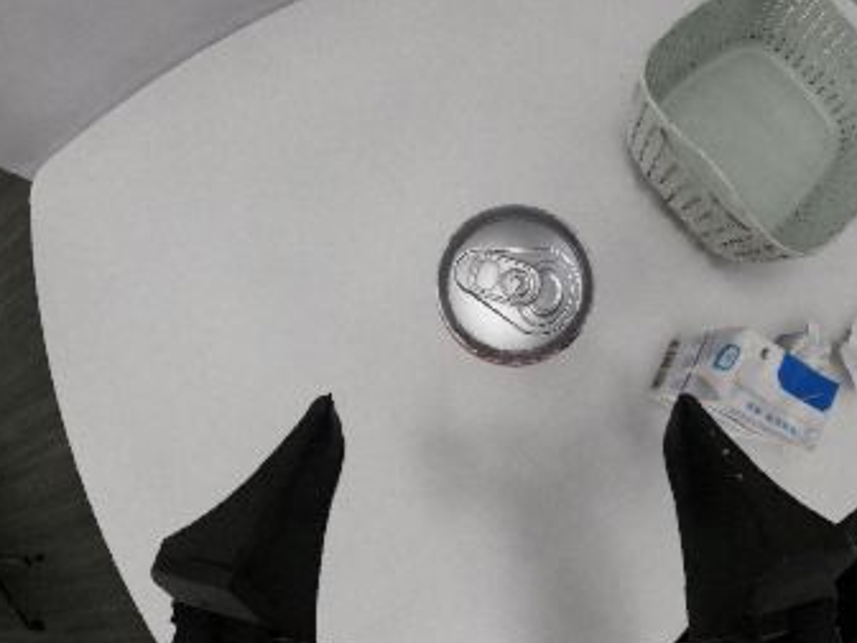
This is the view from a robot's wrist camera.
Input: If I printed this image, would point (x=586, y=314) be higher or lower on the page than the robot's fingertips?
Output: In the image, point (x=586, y=314) appears higher than the robot's fingertips.
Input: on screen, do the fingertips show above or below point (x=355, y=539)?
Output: The fingertips appear above point (x=355, y=539) in the frame.
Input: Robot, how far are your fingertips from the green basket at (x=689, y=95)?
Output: The gap from the gripper tips to the green basket at (x=689, y=95) is around 293 mm.
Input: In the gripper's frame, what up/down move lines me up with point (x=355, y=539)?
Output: For the arm to point straight at point (x=355, y=539), its up/down shift in the tool frame is 185 mm down.
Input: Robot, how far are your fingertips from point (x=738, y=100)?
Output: The gap from the gripper tips to point (x=738, y=100) is around 315 mm.
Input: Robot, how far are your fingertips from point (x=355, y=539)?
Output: The gap from the gripper tips to point (x=355, y=539) is around 216 mm.
